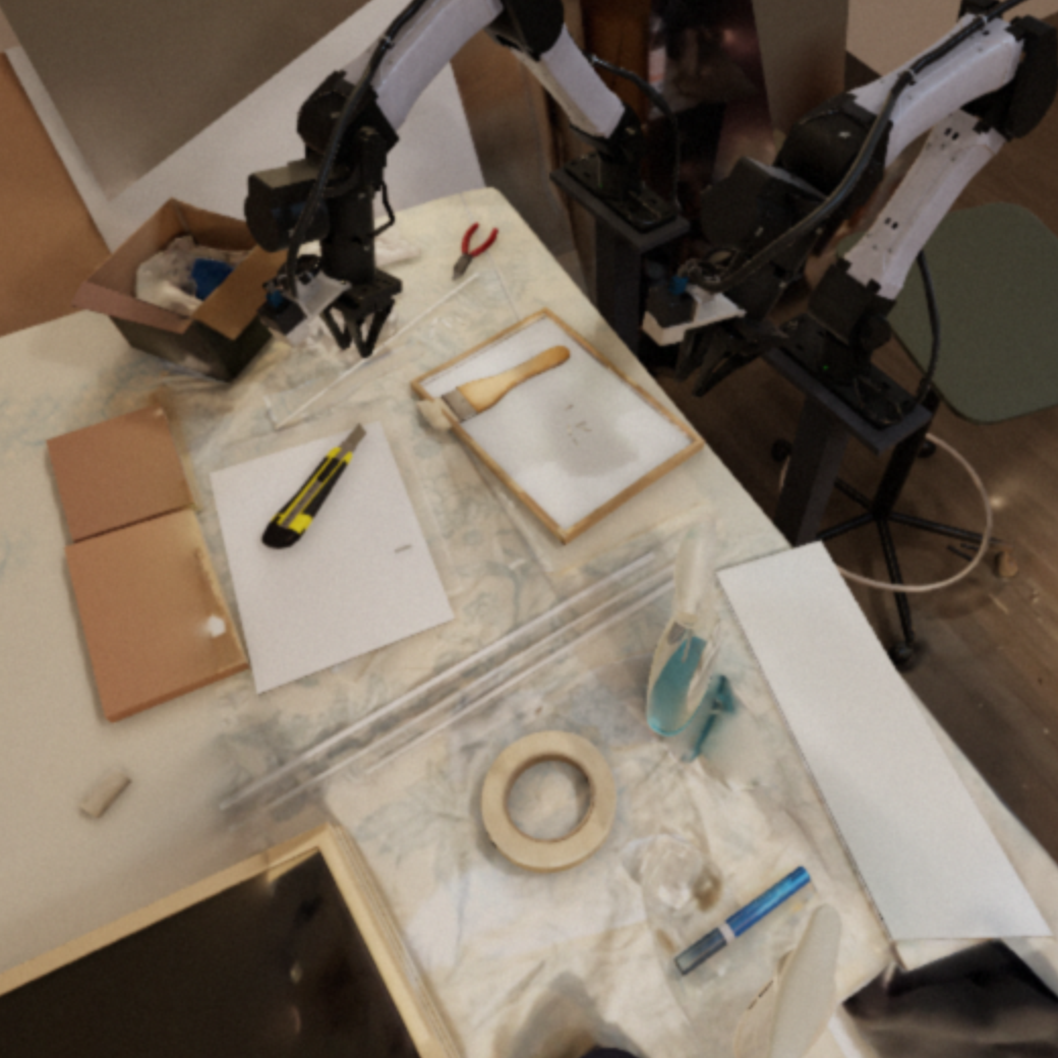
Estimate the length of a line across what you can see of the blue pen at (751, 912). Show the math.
Real span ≈ 13.4 cm
Edges: (677, 969), (807, 871)
Span in the image = sqrt((807 - 677)^2 + (969 - 871)^2) = 163 px
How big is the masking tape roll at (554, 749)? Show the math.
Real span ≈ 12.3 cm
Edges: (548, 730), (548, 872)
Span in the image = 872 - 730 = 142 px
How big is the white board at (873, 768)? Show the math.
Real span ≈ 39.5 cm
Edges: (751, 561), (972, 937)
Span in the image = sqrt((972 - 751)^2 + (937 - 561)^2) = 436 px
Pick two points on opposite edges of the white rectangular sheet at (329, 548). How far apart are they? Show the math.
Real span ≈ 19.5 cm
Edges: (234, 584), (415, 516)
Span in the image = sqrt((415 - 234)^2 + (584 - 516)^2) = 193 px
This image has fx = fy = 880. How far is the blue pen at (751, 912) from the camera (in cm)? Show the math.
Depth = focal length * real span / span in the image = 880 * 13.4 / 163 = 72.3 cm
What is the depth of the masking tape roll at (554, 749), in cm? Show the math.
Depth = focal length * real span / span in the image = 880 * 12.3 / 142 = 76.2 cm
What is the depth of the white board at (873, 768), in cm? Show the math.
Depth = focal length * real span / span in the image = 880 * 39.5 / 436 = 79.7 cm
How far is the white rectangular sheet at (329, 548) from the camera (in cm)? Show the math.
Depth = focal length * real span / span in the image = 880 * 19.5 / 193 = 88.9 cm
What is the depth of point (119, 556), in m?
0.92
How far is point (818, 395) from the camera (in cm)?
107.7
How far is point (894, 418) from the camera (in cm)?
104.6
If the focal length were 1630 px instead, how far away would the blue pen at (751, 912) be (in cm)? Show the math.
Depth = focal length * real span / span in the image = 1630 * 13.4 / 163 = 134.0 cm
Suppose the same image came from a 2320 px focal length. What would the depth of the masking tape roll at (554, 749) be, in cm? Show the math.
Depth = focal length * real span / span in the image = 2320 * 12.3 / 142 = 201.0 cm
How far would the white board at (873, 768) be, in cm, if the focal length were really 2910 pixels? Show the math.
Depth = focal length * real span / span in the image = 2910 * 39.5 / 436 = 263.6 cm
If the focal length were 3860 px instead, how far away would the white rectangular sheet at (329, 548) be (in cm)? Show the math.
Depth = focal length * real span / span in the image = 3860 * 19.5 / 193 = 390.0 cm
